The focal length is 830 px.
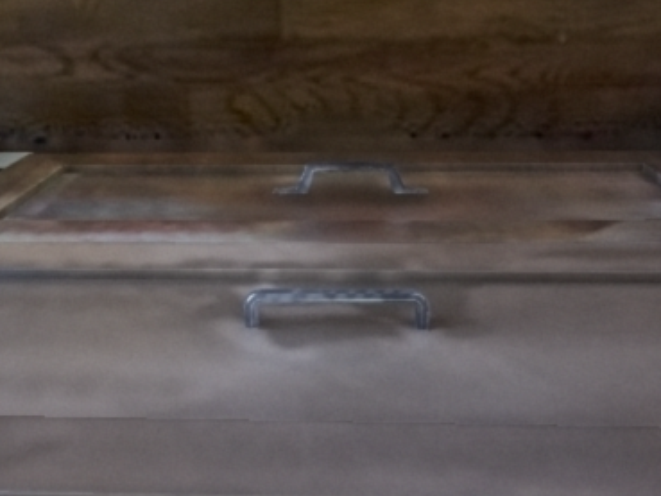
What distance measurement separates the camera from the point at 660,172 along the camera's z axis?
2.531 ft

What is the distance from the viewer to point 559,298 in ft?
1.655

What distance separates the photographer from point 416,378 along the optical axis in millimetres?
407

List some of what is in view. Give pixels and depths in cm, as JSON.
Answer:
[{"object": "drawer", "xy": [113, 194], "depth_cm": 74.3}]

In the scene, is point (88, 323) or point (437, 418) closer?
point (437, 418)

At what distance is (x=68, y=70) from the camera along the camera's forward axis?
38.14 inches

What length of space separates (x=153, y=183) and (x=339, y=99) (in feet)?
0.941

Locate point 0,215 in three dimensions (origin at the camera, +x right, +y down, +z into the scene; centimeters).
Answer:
(-26.7, -2.6, 66.8)

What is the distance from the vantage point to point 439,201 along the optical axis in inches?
28.09

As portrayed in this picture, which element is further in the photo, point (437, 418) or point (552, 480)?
point (437, 418)

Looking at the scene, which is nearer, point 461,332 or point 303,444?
point 303,444

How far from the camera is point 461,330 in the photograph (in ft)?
1.513

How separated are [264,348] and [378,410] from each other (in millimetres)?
87

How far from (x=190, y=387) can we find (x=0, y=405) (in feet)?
0.286

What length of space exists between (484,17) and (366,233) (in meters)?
0.447

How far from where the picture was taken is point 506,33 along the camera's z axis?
37.32 inches

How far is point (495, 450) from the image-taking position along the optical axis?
1.095 ft

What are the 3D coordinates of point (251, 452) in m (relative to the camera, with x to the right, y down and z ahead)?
(-0.032, 0.082, 0.331)
